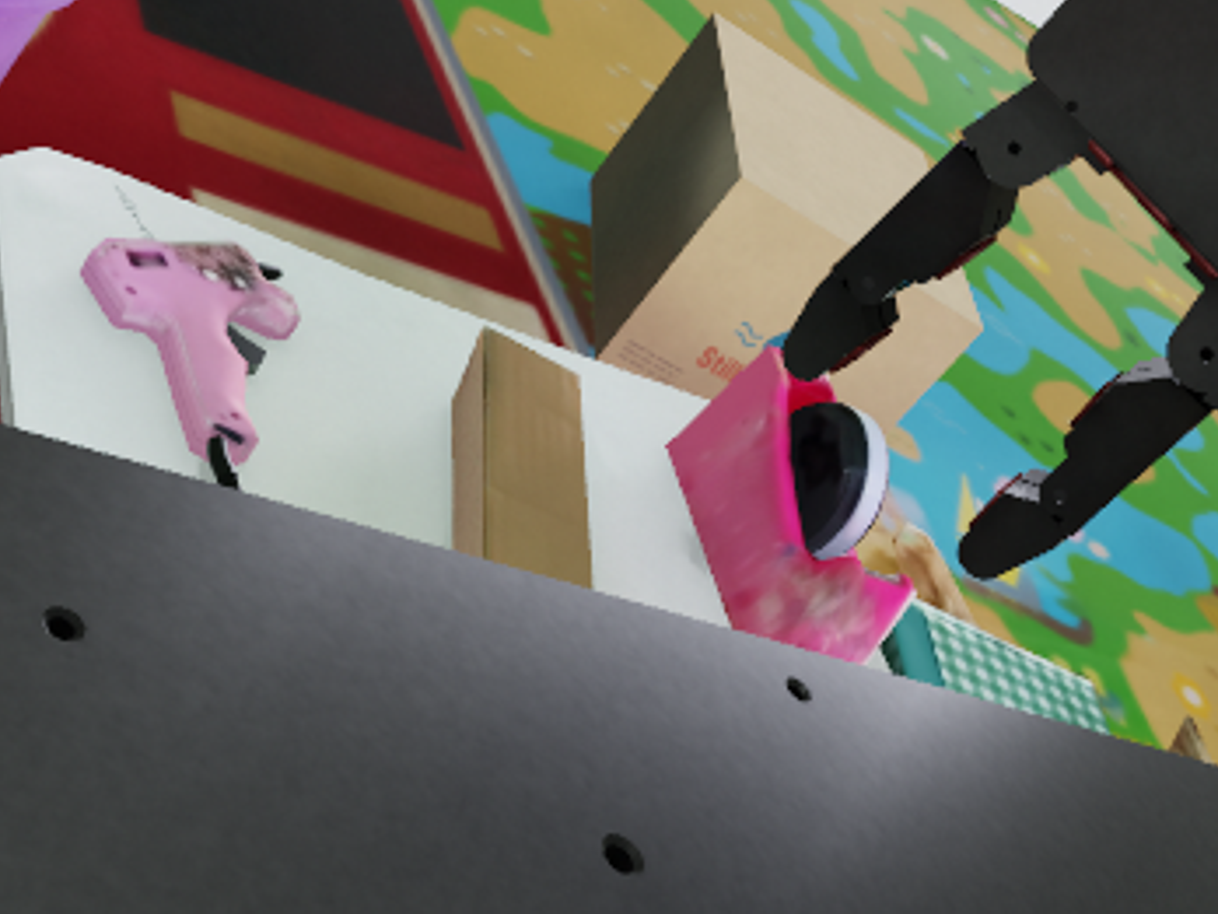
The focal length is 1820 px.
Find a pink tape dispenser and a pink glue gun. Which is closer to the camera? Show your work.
Pink tape dispenser: pixel (764, 439), depth ≈ 97.9 cm
Pink glue gun: pixel (124, 281), depth ≈ 80.6 cm
Comparison: 80.6 < 97.9
Closer to the camera: pink glue gun
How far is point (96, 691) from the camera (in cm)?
38.6
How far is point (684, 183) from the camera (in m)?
1.54
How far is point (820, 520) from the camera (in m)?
0.94
